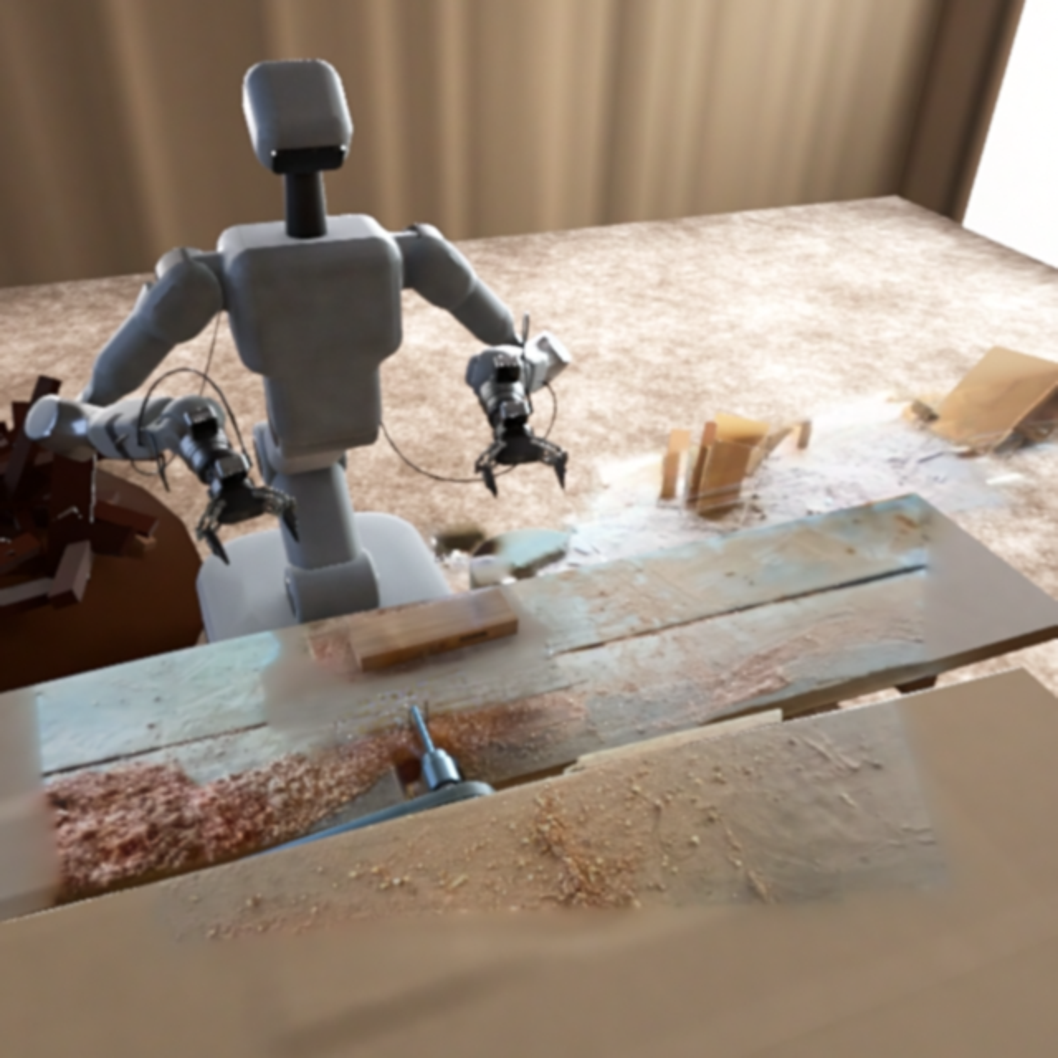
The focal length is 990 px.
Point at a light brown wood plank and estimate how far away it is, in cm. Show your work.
Pixel: (412, 642)
Opposite edges: (352, 649), (512, 609)
Size in the image = √((512 − 352)² + (649 − 609)²) = 165 px
True size ≈ 24.5 cm
Distance from the camera = focal length × true size ÷ size in the image = 990 × 24.5 ÷ 165 = 147.0 cm
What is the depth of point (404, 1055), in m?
0.876
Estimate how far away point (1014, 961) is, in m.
0.997
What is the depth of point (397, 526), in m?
2.586
